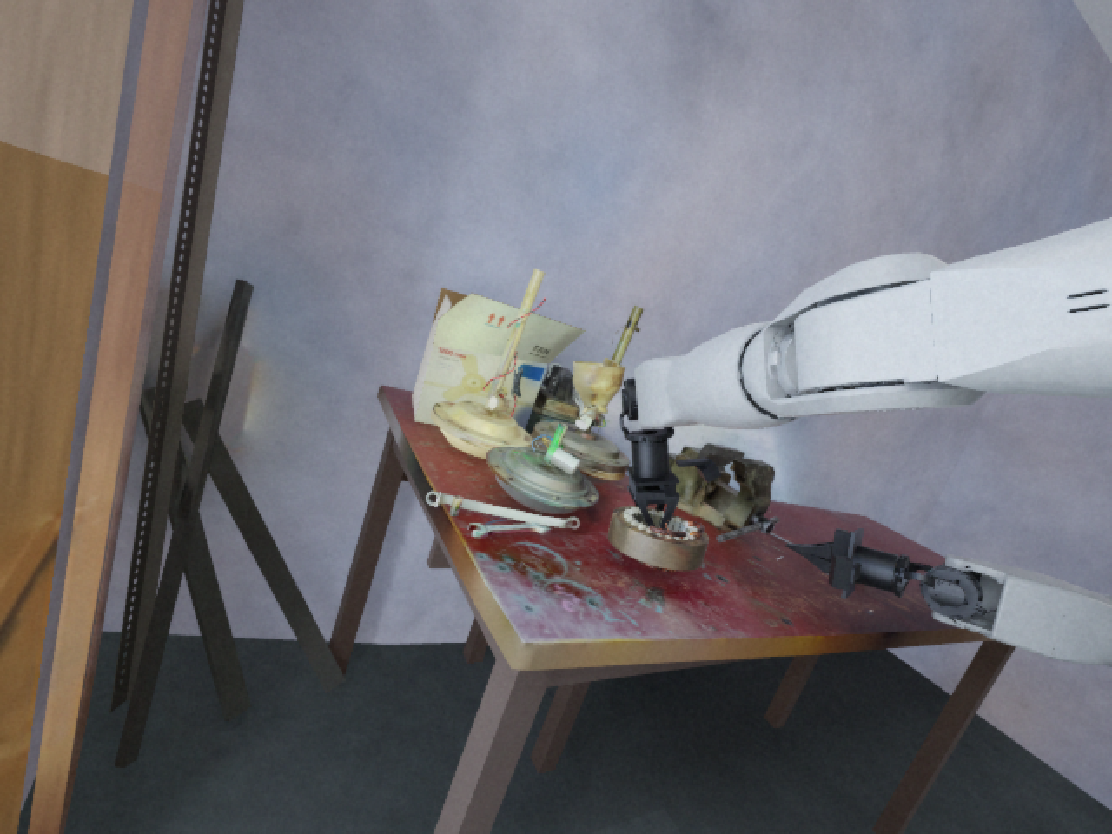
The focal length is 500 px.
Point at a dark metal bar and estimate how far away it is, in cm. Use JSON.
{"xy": [183, 515], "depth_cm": 104.3}
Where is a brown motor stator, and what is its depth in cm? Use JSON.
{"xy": [652, 548], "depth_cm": 68.6}
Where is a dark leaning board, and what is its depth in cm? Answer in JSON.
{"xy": [204, 591], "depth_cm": 114.1}
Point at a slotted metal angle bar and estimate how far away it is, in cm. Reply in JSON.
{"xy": [183, 311], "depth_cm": 102.4}
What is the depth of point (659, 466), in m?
0.769
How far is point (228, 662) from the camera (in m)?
1.162
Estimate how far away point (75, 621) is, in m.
0.600
